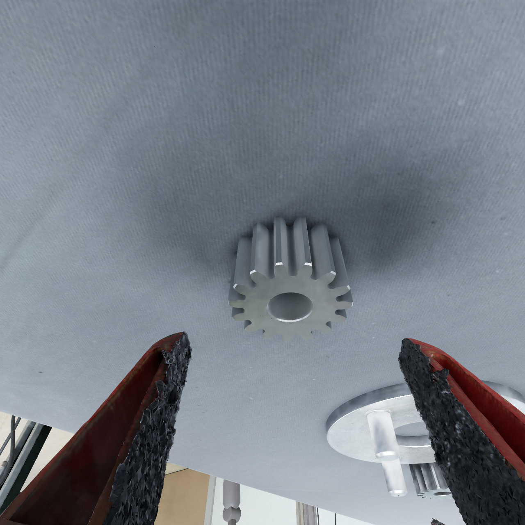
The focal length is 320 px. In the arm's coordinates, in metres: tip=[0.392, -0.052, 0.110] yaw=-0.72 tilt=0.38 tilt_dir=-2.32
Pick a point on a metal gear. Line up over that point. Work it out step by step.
Metal gear: pixel (277, 291)
Going straight down, the gripper lands at: (289, 263)
Gap right in the picture ≈ -0.006 m
Gap up in the picture ≈ 0.011 m (measured in the arm's xy plane; from this camera angle, the point appears below the landing spot)
Picture right, in the arm's axes = (cos(yaw), sin(yaw)) = (cos(-0.72), sin(-0.72)) = (0.752, -0.659)
Picture up, in the arm's axes = (-sin(yaw), cos(yaw)) = (0.659, 0.752)
Move = gap right × picture right + gap up × picture up = -0.006 × (0.752, -0.659) + 0.011 × (0.659, 0.752) = (0.003, 0.012) m
Goal = tip + move = (0.392, -0.052) + (0.003, 0.012) = (0.395, -0.040) m
Length of the move = √(0.003² + 0.012²) = 0.012 m
Lined up before the move (within 0.02 m)? 0.012 < 0.02, so yes
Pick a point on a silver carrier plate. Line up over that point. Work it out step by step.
Silver carrier plate: pixel (350, 426)
Going straight down, the gripper lands at: (289, 263)
Gap right in the picture ≈ 0.048 m
Gap up in the picture ≈ -0.149 m
Picture right, in the arm's axes = (cos(yaw), sin(yaw)) = (cos(-0.72), sin(-0.72)) = (0.752, -0.659)
Picture up, in the arm's axes = (-sin(yaw), cos(yaw)) = (0.659, 0.752)
Move = gap right × picture right + gap up × picture up = 0.048 × (0.752, -0.659) + (-0.149) × (0.659, 0.752) = (-0.062, -0.144) m
Goal = tip + move = (0.392, -0.052) + (-0.062, -0.144) = (0.330, -0.196) m
Length of the move = √((-0.062)² + (-0.144)²) = 0.157 m
Lined up before the move (within 0.02 m)? 0.157 ≥ 0.02, so no
